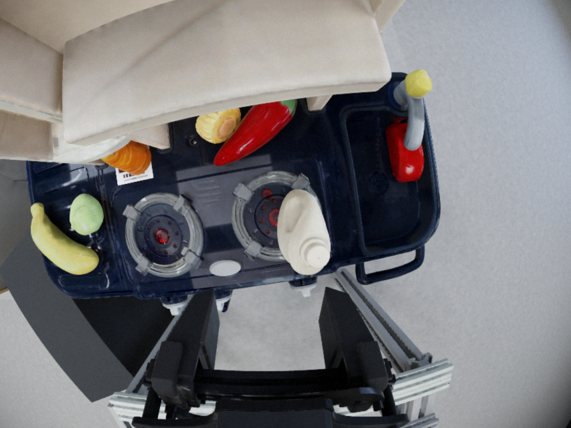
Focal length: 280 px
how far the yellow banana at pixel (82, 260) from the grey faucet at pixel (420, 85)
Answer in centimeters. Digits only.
33.9

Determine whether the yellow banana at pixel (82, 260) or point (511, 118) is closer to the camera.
yellow banana at pixel (82, 260)

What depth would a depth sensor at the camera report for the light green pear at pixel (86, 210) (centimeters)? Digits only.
20.7

